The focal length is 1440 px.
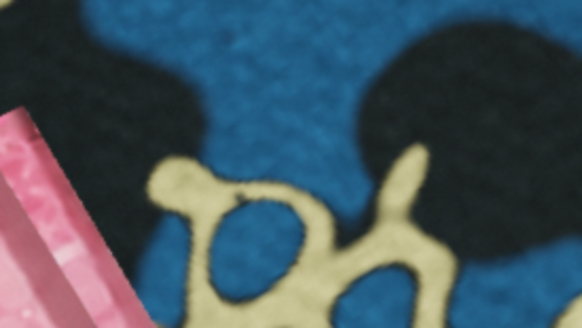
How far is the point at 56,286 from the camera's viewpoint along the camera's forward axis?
15.23 inches

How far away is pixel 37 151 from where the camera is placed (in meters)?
0.483

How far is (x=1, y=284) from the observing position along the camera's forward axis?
0.387 metres

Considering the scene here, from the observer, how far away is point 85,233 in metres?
0.471

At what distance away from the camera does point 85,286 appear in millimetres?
463
